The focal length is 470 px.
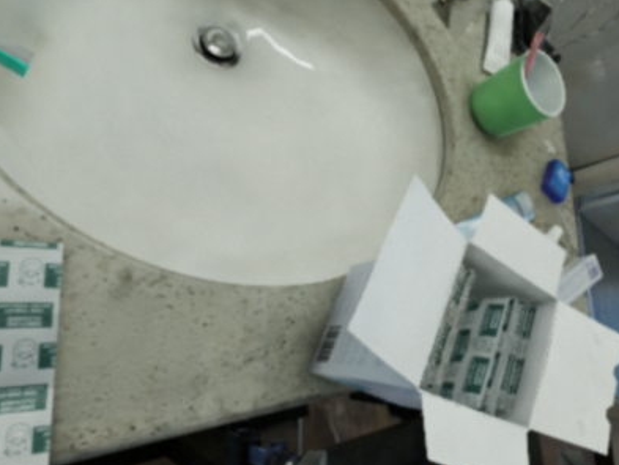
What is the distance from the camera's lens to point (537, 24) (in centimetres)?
57.5

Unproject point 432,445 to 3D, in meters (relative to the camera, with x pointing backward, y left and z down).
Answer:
(-0.242, -0.067, 0.116)

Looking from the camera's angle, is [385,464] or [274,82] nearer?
[385,464]

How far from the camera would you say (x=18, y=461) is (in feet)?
1.008

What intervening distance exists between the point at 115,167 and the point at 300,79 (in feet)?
0.805

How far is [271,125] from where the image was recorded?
0.580m

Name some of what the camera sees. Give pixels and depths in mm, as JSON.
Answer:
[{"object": "white tube", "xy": [503, 33], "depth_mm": 562}, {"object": "white box", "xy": [388, 306], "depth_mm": 239}, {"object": "green cup", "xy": [542, 101], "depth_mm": 518}, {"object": "blue floss case", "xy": [558, 174], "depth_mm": 574}]

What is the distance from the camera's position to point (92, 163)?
477 millimetres

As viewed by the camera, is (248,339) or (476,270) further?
(248,339)

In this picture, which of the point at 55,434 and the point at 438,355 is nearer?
the point at 438,355

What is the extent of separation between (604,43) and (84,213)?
100.4 cm

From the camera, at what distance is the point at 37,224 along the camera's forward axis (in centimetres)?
34.4

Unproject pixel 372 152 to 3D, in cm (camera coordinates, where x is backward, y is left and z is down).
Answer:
(-59.4, -8.4, -10.0)

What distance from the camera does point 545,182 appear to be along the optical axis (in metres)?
0.571

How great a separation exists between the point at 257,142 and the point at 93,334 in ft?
0.951

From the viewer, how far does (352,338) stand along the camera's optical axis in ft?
1.178

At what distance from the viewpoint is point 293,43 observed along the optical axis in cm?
61.5

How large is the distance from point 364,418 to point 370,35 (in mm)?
1096
